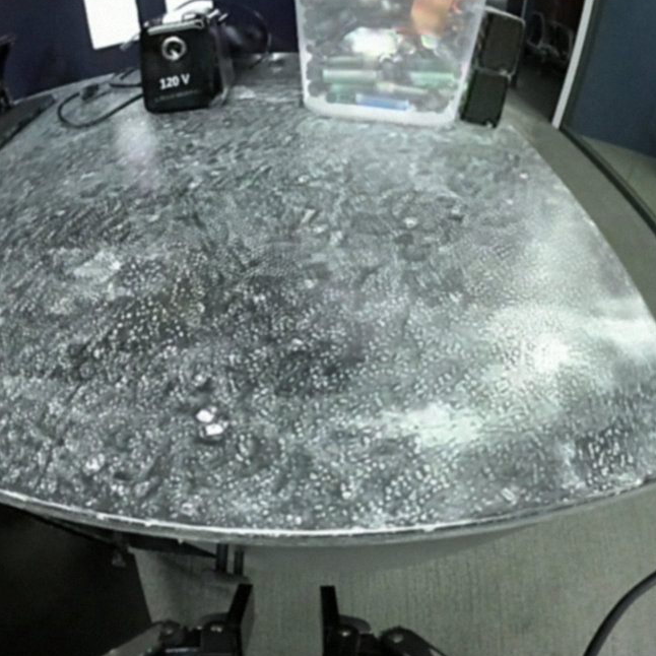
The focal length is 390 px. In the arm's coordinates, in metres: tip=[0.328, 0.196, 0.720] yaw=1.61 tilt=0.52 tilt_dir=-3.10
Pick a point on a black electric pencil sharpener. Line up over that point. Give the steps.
Black electric pencil sharpener: at (172, 44)
Going straight down, the gripper lands at: (304, 588)
Gap right in the picture: about -0.118 m
Gap up in the picture: about 0.393 m
Picture right, in the arm's axes = (cos(yaw), sin(yaw)) = (cos(1.61), sin(1.61)) = (-0.039, 0.999)
Picture up, in the arm's axes = (-sin(yaw), cos(yaw)) = (-0.999, -0.039)
Move = gap right * picture right + gap up * picture up = -0.118 * (-0.039, 0.999) + 0.393 * (-0.999, -0.039) = (-0.388, -0.133) m
Goal = tip + move = (0.328, 0.196) + (-0.388, -0.133) = (-0.060, 0.063) m
Length of the move = sqrt((-0.388)^2 + (-0.133)^2) = 0.410 m
Lined up before moving (within 0.02 m)? 0.410 >= 0.02, so no
